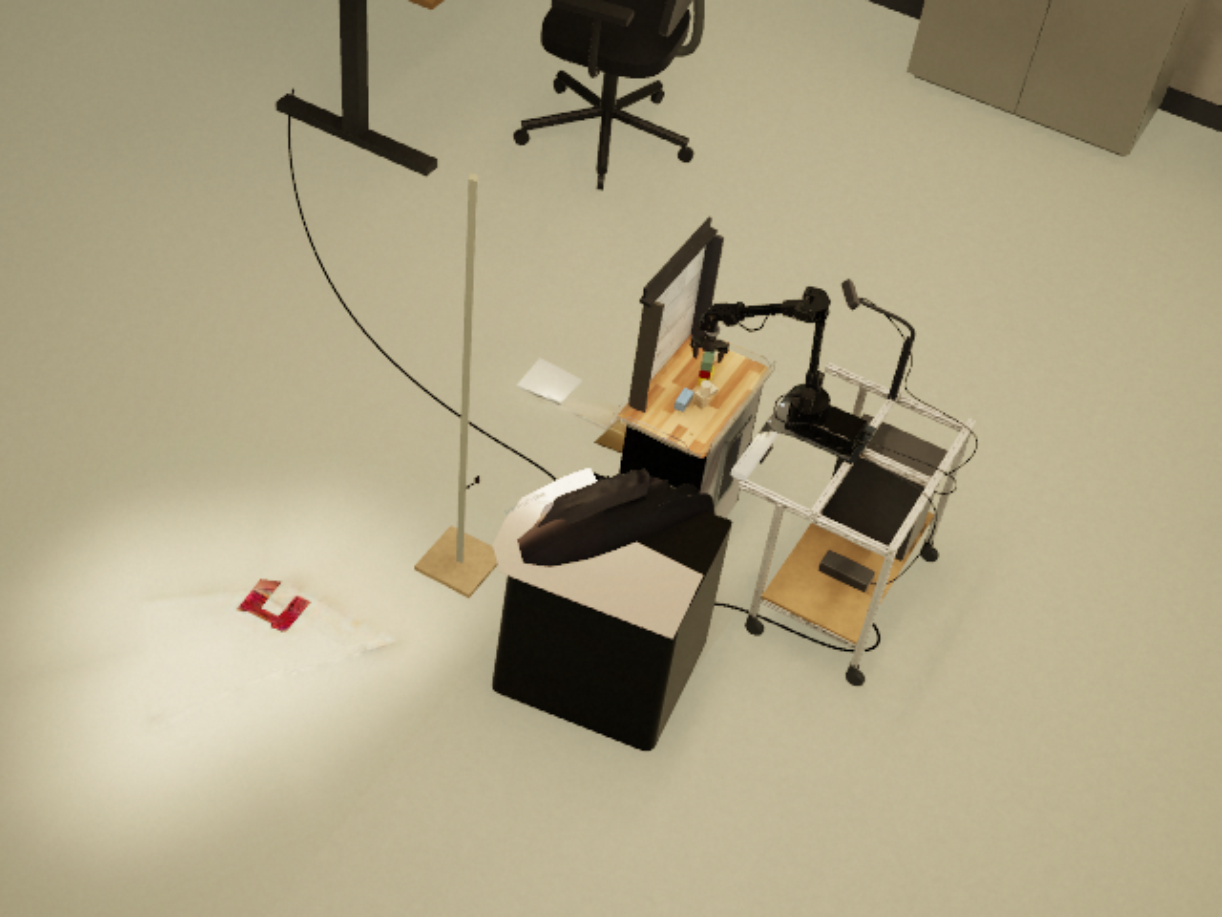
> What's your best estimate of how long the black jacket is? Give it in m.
about 0.46 metres
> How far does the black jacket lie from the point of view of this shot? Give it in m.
about 4.12 metres
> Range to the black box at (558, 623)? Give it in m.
about 4.01 metres
